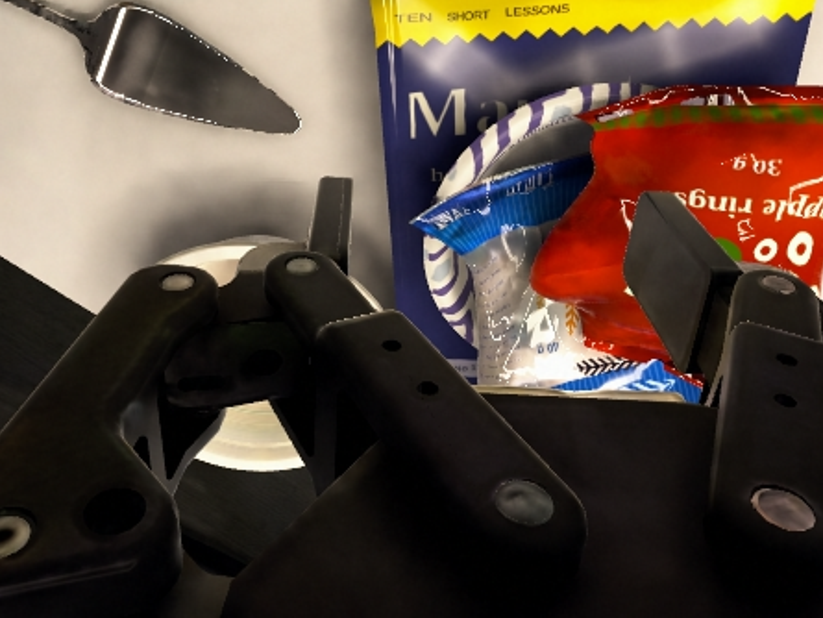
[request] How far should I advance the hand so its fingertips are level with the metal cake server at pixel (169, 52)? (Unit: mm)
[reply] The fingertips would draw even with the metal cake server after a forward move of 220 mm.
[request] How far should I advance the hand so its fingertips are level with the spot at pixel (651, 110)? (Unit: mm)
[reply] The fingertips would draw even with the spot at pixel (651, 110) after a forward move of 138 mm.
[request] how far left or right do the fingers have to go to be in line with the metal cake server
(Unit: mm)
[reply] To line the gripper up with the metal cake server, it needs to move 125 mm left.
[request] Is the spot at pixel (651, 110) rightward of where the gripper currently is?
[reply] yes
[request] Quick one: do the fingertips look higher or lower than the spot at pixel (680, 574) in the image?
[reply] The fingertips are higher in the image.
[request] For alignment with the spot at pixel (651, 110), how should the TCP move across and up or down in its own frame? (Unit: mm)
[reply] To center the spot at pixel (651, 110) on the tool axis, the gripper moves 86 mm right and 21 mm down.
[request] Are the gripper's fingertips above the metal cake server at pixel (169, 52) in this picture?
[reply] No.
